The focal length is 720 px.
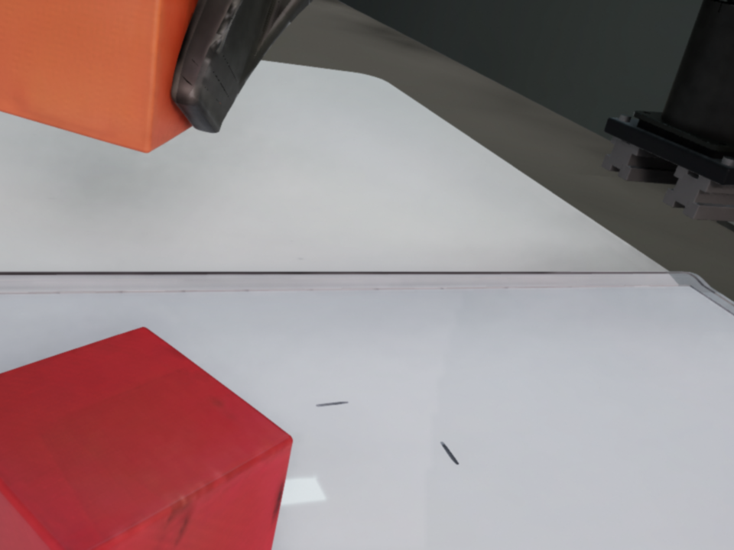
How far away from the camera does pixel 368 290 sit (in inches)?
12.89

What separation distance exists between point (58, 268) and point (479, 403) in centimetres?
18.9

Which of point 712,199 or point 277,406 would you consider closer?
point 277,406

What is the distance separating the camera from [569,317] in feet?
1.13

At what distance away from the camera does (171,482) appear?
0.409 feet

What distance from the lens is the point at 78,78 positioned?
0.524ft

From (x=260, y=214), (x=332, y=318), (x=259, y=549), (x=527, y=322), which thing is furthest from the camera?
(x=260, y=214)

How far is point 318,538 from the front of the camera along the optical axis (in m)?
0.19

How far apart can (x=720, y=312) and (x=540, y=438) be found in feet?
0.66

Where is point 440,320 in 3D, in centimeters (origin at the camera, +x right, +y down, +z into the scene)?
(3.1, 2.0, 31.3)

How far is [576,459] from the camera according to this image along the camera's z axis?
0.791 ft

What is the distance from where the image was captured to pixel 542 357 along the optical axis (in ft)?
0.99

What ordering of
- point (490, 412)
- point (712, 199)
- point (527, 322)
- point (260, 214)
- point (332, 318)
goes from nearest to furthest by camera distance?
point (490, 412) → point (332, 318) → point (527, 322) → point (260, 214) → point (712, 199)

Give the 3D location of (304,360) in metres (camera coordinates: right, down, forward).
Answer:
(-0.023, 0.031, 0.260)

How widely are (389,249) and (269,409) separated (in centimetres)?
19.4

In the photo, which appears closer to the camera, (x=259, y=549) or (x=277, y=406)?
(x=259, y=549)

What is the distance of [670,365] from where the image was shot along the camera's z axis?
0.32m

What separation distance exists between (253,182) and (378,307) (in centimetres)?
17.8

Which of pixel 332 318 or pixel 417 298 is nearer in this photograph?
pixel 332 318

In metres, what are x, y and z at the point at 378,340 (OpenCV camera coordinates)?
(0.004, 0.026, 0.285)

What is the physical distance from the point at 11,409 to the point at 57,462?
0.02 metres

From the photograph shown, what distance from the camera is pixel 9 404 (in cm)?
13.4

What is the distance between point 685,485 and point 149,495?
0.19 metres
